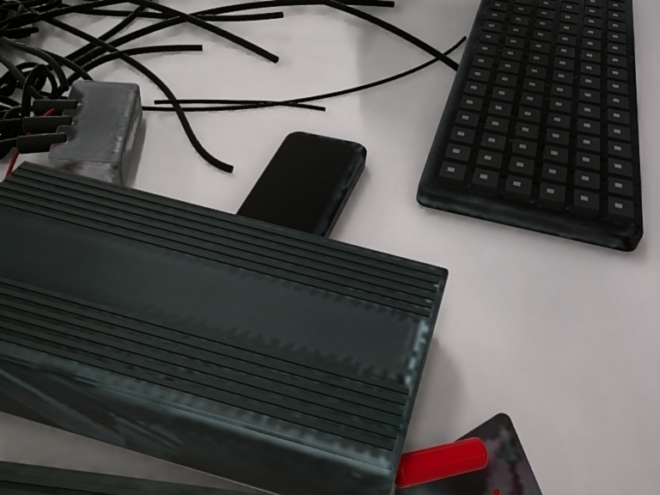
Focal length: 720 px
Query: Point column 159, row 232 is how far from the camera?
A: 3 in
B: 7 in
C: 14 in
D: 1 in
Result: C: 14 in
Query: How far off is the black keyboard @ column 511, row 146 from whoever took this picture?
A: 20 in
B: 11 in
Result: A: 20 in
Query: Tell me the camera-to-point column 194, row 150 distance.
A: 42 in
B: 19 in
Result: B: 19 in
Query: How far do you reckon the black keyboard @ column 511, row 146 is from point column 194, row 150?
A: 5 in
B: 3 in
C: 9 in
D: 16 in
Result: C: 9 in
